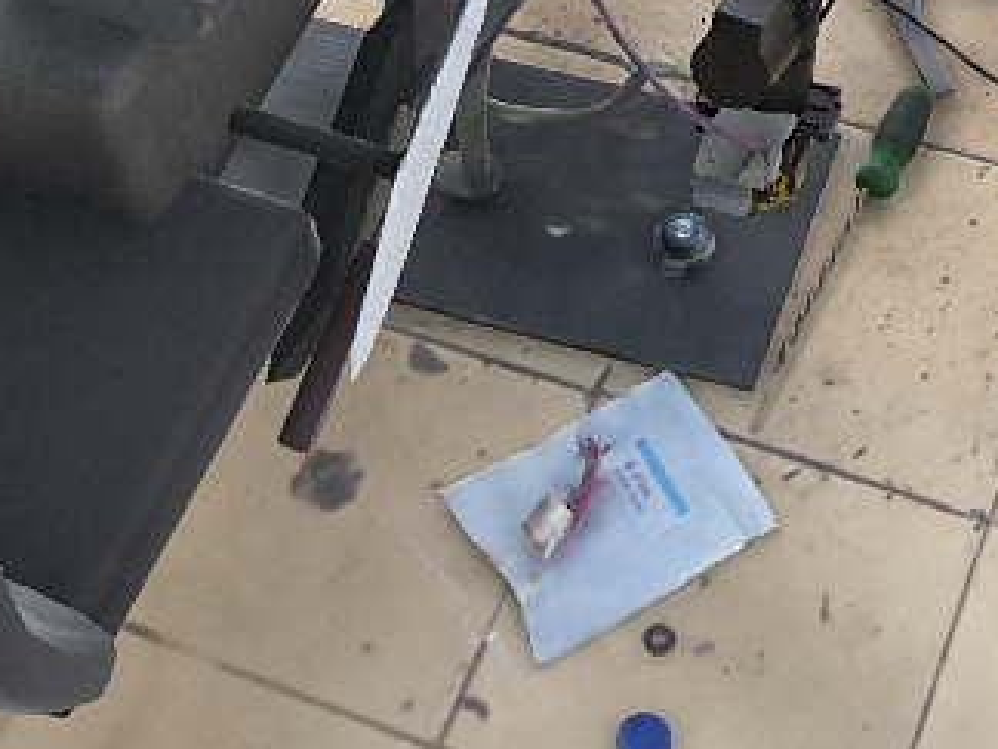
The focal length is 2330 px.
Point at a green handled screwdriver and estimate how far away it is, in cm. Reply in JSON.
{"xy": [916, 109], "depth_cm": 180.8}
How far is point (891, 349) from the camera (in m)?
1.723
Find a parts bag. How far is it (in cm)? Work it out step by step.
Pixel: (571, 556)
Edges: (502, 573), (726, 445)
Apparent size = √((726 − 502)² + (573 − 445)²) = 258 px
Actual size ≈ 19.1 cm
Depth = focal length × actual size ÷ apparent size = 2330 × 19.1 ÷ 258 = 172.5 cm
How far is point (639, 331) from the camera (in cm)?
175.5
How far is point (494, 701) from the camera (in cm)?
161.0
